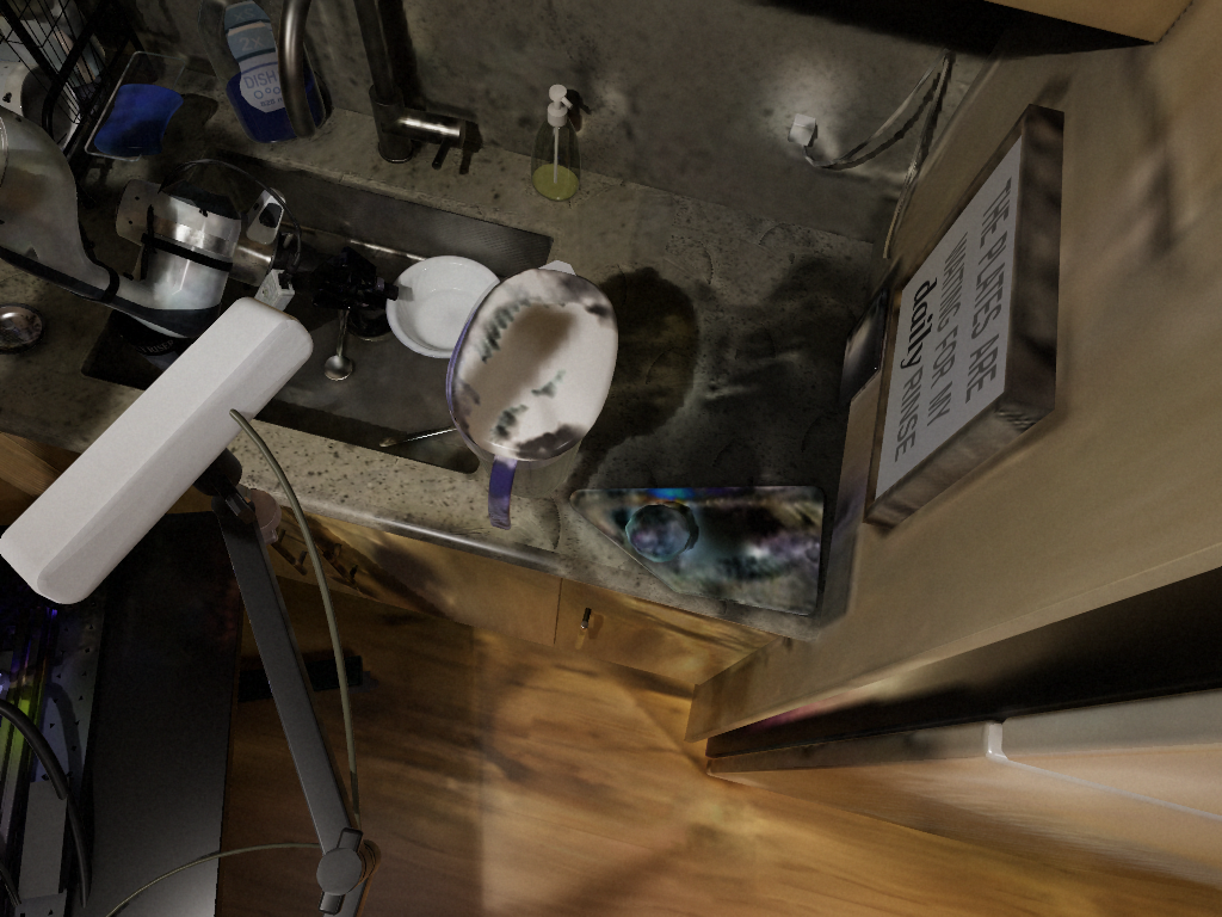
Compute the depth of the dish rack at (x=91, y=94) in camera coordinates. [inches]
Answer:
approx. 44.3 inches
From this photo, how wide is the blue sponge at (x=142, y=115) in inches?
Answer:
approx. 3.0 inches
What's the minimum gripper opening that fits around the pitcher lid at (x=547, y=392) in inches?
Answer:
approx. 5.9 inches
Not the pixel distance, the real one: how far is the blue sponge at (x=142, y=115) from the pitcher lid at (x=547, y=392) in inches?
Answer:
approx. 29.3 inches
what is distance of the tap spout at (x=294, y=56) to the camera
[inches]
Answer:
approx. 32.4 inches
